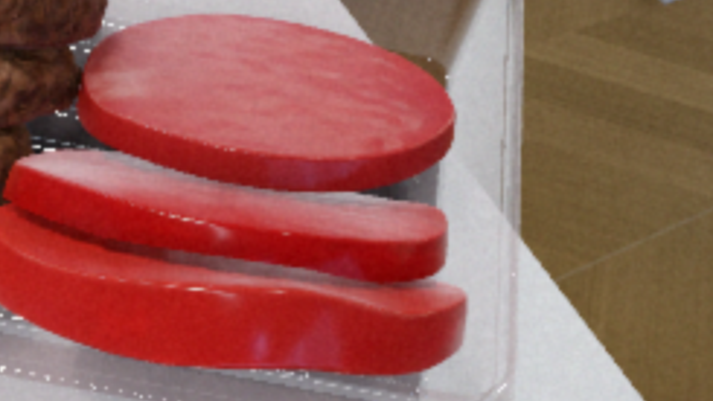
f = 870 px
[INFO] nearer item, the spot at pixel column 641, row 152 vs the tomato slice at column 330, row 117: the tomato slice at column 330, row 117
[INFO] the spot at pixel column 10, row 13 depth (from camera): 165 mm
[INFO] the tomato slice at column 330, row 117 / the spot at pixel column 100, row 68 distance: 52 mm
